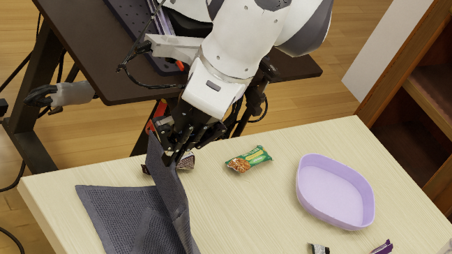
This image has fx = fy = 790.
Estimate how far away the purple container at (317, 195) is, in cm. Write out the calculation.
Physical size ~ 18.7 cm
Edge pixels: (296, 176), (375, 211)
Size in the image = sqrt((375 - 296)**2 + (211 - 176)**2) = 86 px
Distance = focal length * physical size / size in the image = 790 * 18.7 / 86 = 171.8 cm
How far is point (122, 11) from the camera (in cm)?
158.5
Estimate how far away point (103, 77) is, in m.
1.44
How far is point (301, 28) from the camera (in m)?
1.13
